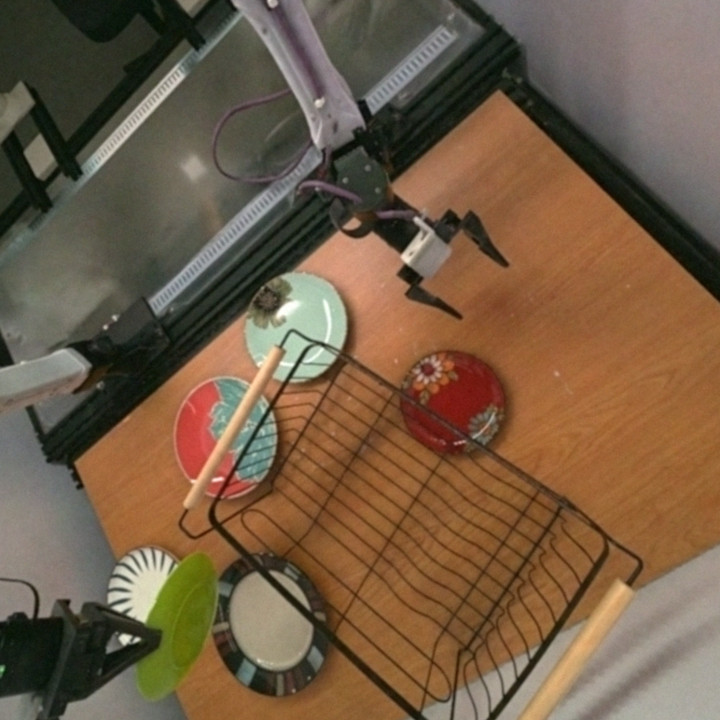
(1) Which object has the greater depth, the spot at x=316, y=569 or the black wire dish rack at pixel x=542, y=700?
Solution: the spot at x=316, y=569
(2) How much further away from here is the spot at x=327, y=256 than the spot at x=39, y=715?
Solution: 322 mm
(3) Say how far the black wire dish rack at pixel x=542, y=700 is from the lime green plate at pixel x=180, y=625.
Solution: 397 mm
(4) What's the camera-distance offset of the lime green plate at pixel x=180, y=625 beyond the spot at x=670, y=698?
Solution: 79 mm
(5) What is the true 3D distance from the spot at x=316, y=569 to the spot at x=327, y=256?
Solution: 545 mm
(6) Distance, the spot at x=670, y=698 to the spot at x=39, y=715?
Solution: 603 mm
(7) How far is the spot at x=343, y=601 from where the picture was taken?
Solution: 669 mm
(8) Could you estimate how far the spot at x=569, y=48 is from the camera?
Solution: 559 mm
